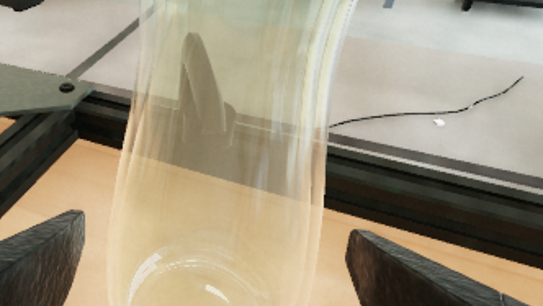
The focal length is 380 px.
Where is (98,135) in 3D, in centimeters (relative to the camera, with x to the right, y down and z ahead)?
(-8.8, -0.9, 17.2)

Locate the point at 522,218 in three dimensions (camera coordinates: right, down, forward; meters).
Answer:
(0.078, 0.022, 0.166)

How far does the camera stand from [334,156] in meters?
0.175

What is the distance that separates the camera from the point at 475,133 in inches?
69.44

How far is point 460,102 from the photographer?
6.399 feet

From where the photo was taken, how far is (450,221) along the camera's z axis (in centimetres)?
17.5

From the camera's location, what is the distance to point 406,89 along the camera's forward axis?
1975 millimetres

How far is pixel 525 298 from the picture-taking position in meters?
0.165

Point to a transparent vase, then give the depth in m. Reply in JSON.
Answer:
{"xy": [252, 71], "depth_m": 0.051}

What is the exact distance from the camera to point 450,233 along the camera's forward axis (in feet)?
0.567

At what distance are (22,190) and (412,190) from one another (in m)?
0.155

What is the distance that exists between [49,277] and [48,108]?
0.110m

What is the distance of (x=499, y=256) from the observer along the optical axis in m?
0.176

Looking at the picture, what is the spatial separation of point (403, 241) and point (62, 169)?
5.77 inches
